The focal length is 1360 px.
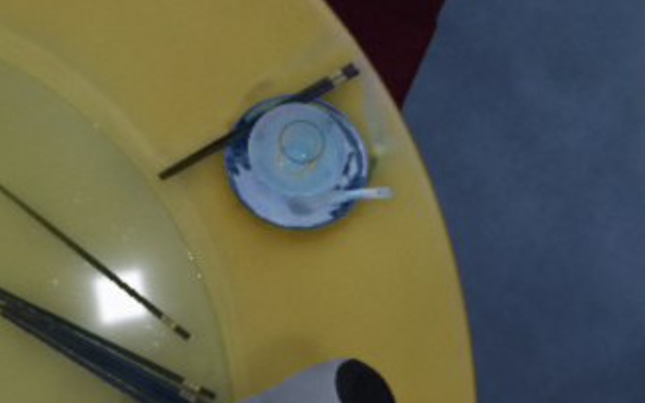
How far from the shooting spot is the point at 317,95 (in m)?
1.57

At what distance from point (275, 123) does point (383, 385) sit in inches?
18.01

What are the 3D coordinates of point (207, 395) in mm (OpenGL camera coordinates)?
(-120, -203, -1437)

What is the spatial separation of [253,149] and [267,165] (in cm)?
3.4

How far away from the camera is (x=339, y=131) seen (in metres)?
1.54

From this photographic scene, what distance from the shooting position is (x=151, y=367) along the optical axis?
4.718ft

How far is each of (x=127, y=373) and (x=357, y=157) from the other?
0.36 m

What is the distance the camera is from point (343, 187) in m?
1.56

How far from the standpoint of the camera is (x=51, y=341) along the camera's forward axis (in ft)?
4.70

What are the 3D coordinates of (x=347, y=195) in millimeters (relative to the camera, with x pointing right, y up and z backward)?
(28, 7, -1543)

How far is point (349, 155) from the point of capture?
1.57 m

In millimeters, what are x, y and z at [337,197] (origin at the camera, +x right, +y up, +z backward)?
(17, 5, -1547)

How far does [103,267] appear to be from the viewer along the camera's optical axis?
146.5 cm

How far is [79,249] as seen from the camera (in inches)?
57.77

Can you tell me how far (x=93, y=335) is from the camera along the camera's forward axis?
1440mm
